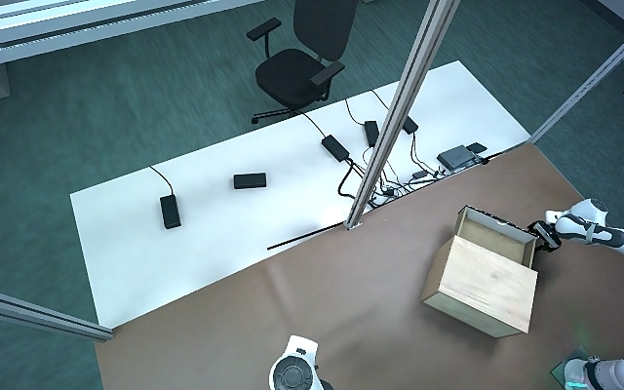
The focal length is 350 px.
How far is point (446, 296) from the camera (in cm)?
135.2
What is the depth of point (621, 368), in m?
1.11
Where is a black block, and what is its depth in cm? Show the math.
Location: (244, 184)
Opposite edges: (234, 182), (266, 179)
Apparent span = √((266 - 234)² + (182 - 179)²) = 32 px
Physical span ≈ 15.6 cm
Depth = focal length × physical span / apparent span = 350 × 15.6 / 32 = 170.6 cm
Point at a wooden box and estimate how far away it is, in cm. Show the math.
Location: (494, 262)
Opposite edges: (466, 323), (514, 224)
Apparent span = √((514 - 466)² + (323 - 224)²) = 110 px
Physical span ≈ 47.0 cm
Depth = focal length × physical span / apparent span = 350 × 47.0 / 110 = 149.5 cm
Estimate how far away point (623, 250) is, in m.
1.17
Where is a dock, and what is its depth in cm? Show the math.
Location: (455, 159)
Opposite edges: (442, 163), (468, 150)
Apparent span = √((468 - 442)² + (163 - 150)²) = 29 px
Physical span ≈ 16.5 cm
Depth = focal length × physical span / apparent span = 350 × 16.5 / 29 = 199.1 cm
